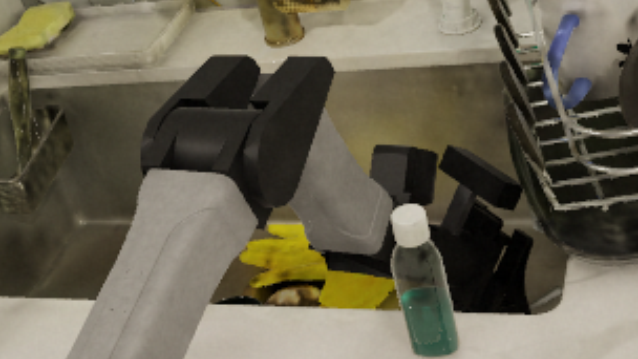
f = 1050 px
Tell which is farther away: the white tray @ (91, 34) or the clear bottle @ (418, 318).
Answer:
the white tray
How far does the camera sit from the spot at (490, 93) in centimetres?
Answer:
114.6 cm
Is the spot at (213, 313) set back farther from the camera than the dish brush @ (22, 110)?
Answer:
no
Okay, the spot at (238, 179) versus the spot at (618, 307): which one's closer to the camera?
Answer:
the spot at (238, 179)
So how far is the dish brush @ (22, 110) from the clear bottle @ (418, 318) in centimetres?
Answer:
73.6 cm
Depth reading at the spot at (68, 248) in centimetres?
Answer:
139.2 cm
Which of the two, the spot at (498, 143) or the spot at (445, 160), is further from the camera?
Answer:
the spot at (498, 143)
Measure the straight-line distance from the spot at (490, 93) to the white tray @ (91, 34). Measure in centimetres.
Answer:
53.6 cm
